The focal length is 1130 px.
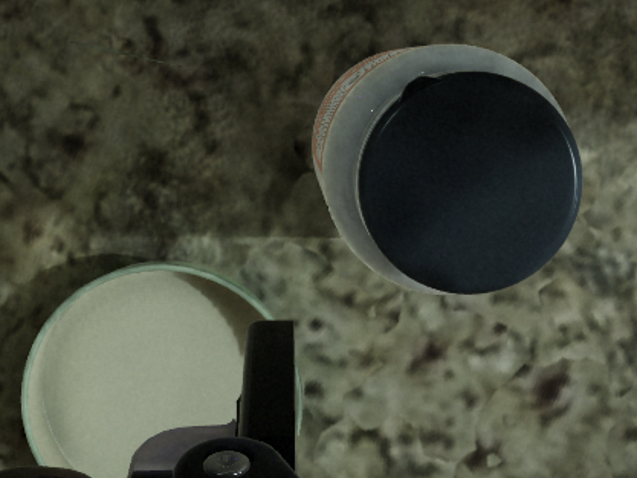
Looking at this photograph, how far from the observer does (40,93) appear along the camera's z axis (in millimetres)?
299

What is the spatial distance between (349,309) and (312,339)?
0.52 inches

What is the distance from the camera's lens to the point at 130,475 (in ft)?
0.414

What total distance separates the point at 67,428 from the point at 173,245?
0.193ft

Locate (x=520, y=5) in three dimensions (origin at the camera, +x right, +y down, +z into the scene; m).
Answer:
(0.054, -0.062, 0.300)

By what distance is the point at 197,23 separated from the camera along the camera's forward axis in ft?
0.975

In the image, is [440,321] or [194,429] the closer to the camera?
[194,429]

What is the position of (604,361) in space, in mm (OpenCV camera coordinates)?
(79, 34, 315)

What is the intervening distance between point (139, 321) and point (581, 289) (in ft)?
0.398

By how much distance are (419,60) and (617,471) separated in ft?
0.516

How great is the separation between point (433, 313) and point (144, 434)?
3.40 inches

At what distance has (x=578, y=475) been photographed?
0.320 meters

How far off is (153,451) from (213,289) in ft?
0.579

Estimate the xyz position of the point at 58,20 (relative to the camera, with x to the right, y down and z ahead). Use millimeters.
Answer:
(-69, -58, 296)

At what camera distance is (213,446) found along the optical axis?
119 mm

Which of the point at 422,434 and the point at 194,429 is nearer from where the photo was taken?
the point at 194,429

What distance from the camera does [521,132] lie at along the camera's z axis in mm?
198

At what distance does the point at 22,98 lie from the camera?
29.9cm

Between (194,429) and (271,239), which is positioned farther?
(271,239)

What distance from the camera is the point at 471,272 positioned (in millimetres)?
202

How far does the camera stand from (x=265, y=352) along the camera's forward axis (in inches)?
5.84
